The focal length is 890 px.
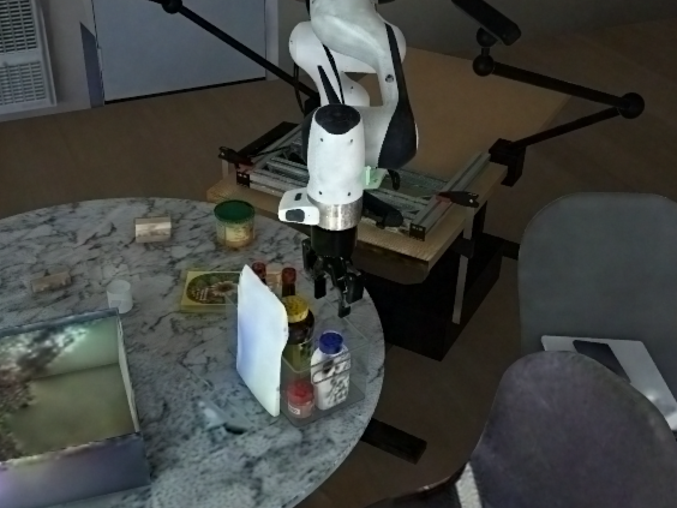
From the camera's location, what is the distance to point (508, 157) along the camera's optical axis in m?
2.324

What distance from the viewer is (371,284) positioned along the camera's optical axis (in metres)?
2.683

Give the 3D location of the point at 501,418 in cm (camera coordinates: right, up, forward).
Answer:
(31.2, -31.5, 171.8)

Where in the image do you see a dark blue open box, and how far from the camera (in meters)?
(75, 374), 1.580 meters

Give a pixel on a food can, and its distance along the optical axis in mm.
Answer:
(240, 208), 1941 mm

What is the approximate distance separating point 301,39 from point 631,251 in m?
0.915

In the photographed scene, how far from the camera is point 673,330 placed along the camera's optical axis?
215.5 cm

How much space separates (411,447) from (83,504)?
116.1cm

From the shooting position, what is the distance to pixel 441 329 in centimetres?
257.4

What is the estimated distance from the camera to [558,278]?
2.136 metres

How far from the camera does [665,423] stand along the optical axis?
1.452m

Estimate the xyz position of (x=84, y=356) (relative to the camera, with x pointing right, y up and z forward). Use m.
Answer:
(-0.448, -0.180, 1.578)

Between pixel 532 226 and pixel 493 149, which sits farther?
pixel 493 149

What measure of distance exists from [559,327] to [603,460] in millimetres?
641

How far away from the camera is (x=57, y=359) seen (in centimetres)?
156.3

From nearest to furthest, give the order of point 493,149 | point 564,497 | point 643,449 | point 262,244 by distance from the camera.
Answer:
1. point 643,449
2. point 564,497
3. point 262,244
4. point 493,149

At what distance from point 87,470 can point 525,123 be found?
1682mm

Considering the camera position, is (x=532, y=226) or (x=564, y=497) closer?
(x=564, y=497)

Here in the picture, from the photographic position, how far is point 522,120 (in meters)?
2.569
